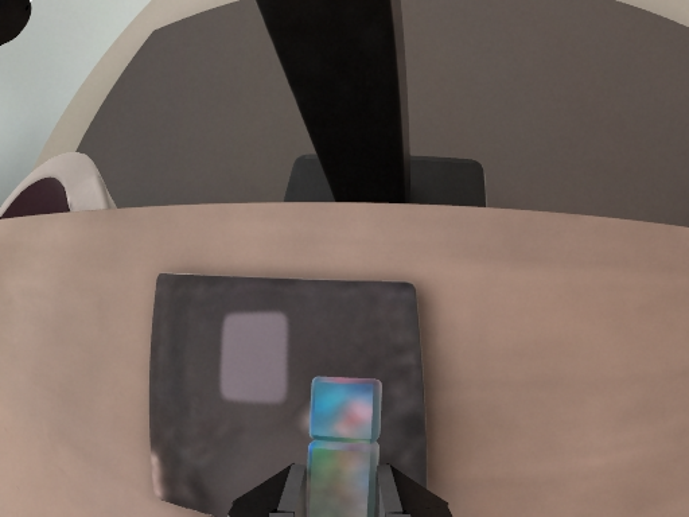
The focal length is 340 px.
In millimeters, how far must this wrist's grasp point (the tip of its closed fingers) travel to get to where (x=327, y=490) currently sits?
9

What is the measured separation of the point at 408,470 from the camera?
0.159 meters

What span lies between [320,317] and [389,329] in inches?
1.64

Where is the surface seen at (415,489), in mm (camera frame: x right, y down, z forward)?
(26, 86, 103)

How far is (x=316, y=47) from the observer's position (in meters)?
0.342

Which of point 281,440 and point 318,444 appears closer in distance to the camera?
point 318,444

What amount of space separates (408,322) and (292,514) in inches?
4.92

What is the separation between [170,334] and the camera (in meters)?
0.214

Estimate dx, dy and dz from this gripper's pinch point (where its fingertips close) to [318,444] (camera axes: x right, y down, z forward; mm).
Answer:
(-9, -23, 4)

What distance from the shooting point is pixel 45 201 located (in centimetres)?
51.4

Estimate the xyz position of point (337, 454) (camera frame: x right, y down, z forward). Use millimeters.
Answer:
(-3, 81, 123)

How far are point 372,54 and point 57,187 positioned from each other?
0.614 meters

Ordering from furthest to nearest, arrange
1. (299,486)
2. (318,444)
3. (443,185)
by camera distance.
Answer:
(443,185) > (318,444) > (299,486)

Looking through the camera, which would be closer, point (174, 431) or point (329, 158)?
point (174, 431)

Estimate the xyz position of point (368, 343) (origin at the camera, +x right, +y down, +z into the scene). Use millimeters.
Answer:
(14, 49, 189)

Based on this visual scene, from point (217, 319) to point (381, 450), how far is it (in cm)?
13.2

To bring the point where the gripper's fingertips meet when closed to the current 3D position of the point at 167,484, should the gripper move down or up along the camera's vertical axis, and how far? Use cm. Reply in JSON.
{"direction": "down", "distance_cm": 5.3}

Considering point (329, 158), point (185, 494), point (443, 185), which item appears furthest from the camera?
point (443, 185)

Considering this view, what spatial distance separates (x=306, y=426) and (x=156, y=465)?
11.9 centimetres

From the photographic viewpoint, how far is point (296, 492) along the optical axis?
0.102m

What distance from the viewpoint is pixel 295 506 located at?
9.2 centimetres

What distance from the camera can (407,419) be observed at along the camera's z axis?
0.557 ft

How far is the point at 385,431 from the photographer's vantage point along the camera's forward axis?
16.9 centimetres

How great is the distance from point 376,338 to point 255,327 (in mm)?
76

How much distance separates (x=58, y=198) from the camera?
0.512m

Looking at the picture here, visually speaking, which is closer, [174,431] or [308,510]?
[308,510]

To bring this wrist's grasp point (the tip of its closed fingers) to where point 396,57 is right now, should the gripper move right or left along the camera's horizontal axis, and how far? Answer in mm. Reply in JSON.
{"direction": "right", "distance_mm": 64}
